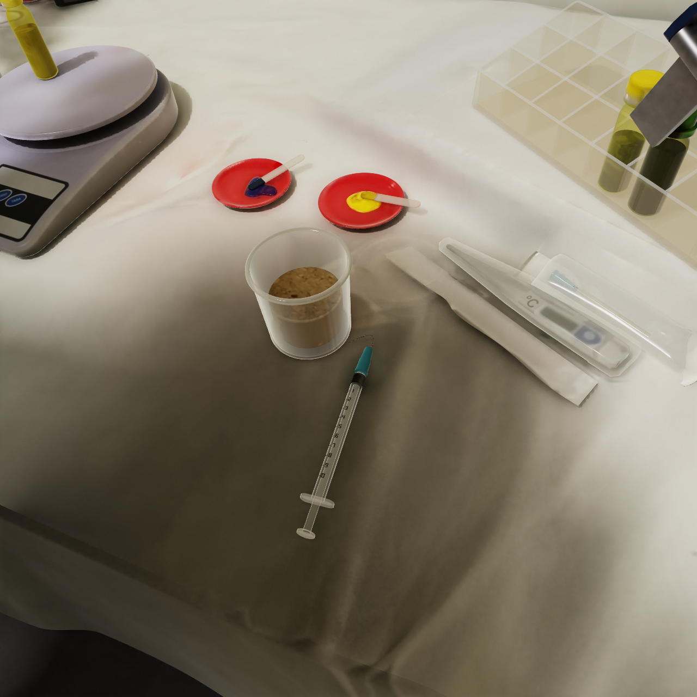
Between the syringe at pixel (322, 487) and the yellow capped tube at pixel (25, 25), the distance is 0.436 meters.
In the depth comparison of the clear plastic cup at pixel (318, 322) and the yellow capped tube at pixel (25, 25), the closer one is the clear plastic cup.
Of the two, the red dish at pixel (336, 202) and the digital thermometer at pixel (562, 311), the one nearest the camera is the digital thermometer.
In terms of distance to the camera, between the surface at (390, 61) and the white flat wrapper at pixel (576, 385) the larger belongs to the surface at (390, 61).
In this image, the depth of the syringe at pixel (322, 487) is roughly 0.278 meters.
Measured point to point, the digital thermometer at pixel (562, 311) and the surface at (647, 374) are 0.056 meters apart.
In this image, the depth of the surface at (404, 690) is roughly 0.218 meters.
